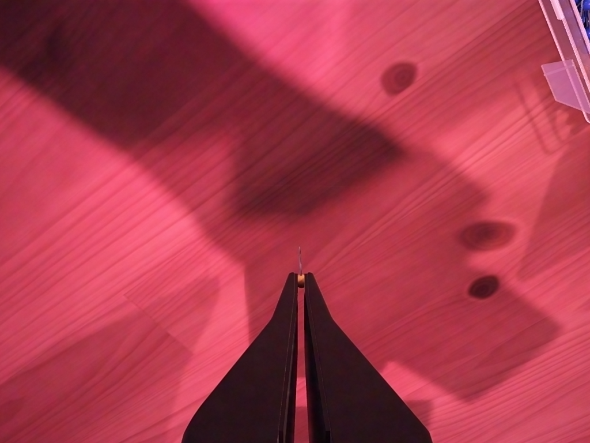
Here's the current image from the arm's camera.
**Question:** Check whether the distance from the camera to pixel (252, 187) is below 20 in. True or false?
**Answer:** True.

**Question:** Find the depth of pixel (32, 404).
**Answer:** 10.2 in, roughly.

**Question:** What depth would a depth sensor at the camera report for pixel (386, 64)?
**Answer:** Somewhere near 7.5 in.

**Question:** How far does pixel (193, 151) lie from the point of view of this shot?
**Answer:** 7.9 in from the camera.

